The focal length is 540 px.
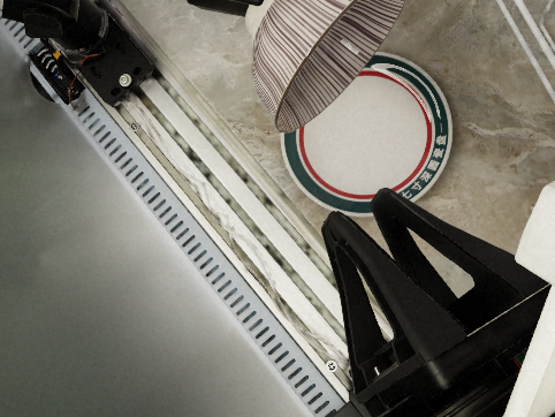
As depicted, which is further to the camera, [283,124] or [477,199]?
[477,199]

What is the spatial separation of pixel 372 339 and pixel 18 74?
2.008 feet

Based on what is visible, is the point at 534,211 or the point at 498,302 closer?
the point at 534,211

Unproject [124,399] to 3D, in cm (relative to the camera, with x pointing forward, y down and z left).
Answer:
(60.7, 21.5, 17.3)

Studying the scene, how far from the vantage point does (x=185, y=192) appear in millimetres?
632

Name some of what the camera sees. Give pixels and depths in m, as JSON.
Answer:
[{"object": "white wire dish rack", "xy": [532, 27], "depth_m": 0.467}, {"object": "striped container", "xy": [322, 32], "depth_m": 0.267}]

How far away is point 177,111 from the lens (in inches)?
25.07

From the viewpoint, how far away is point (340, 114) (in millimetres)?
597

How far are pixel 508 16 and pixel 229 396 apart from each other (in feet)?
1.557

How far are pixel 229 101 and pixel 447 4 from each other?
0.260 meters

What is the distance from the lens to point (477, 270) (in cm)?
22.1

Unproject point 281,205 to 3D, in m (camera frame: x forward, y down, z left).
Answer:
(0.604, -0.003, -0.004)

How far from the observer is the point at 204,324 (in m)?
0.602

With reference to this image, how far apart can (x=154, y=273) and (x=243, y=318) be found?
0.377 ft

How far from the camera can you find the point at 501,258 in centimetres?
22.1

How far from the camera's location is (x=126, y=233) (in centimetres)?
62.9

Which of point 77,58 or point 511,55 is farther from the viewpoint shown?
point 77,58

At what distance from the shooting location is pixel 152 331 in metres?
0.611
